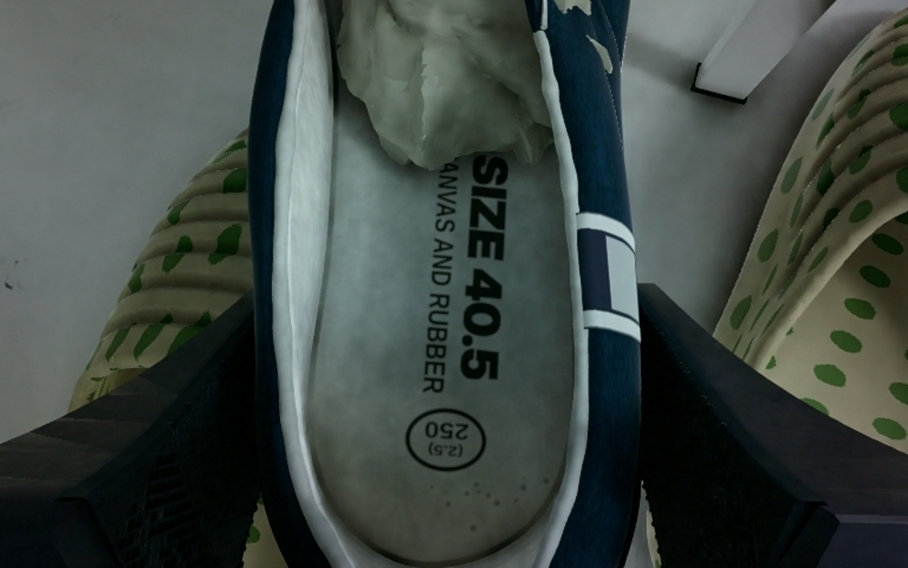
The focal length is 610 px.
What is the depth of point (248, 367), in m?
0.10
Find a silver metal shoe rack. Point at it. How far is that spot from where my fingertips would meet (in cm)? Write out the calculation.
Where the fingertips would meet: pixel (448, 314), depth ≈ 13.1 cm
Silver metal shoe rack: pixel (739, 76), depth ≈ 22.6 cm
Forward = object depth − fingertip depth = 22.6 − 13.1 = 9.5 cm
Right of the fingertips ≈ 10.7 cm
Down from the fingertips ≈ -8.4 cm
Total distance = √(forward² + right² + down²) = √(9.5² + 10.7² + (-8.4)²) = 16.6 cm
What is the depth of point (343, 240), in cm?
13.4
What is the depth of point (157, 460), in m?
0.07
